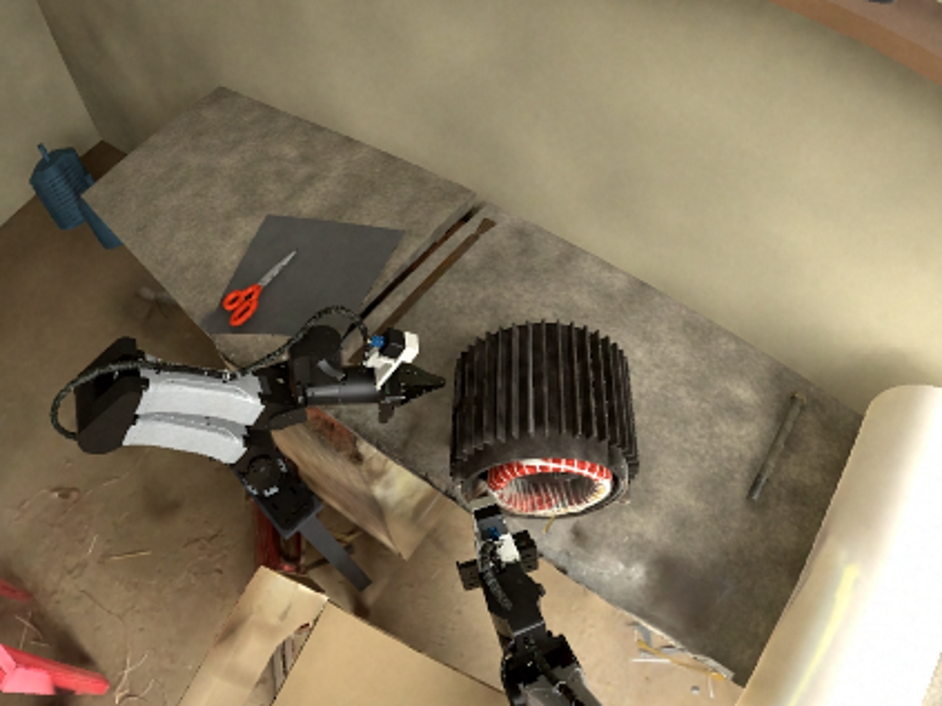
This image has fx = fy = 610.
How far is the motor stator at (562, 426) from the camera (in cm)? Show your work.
Actual size ~ 23.9 cm
Opposite edges: (452, 426), (634, 426)
Size in the image = 634 - 452 = 182 px
Depth = focal length * actual size / size in the image = 610 * 23.9 / 182 = 80.1 cm
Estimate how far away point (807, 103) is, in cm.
69.1
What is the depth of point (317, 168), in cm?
131.3
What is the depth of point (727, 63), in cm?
71.8
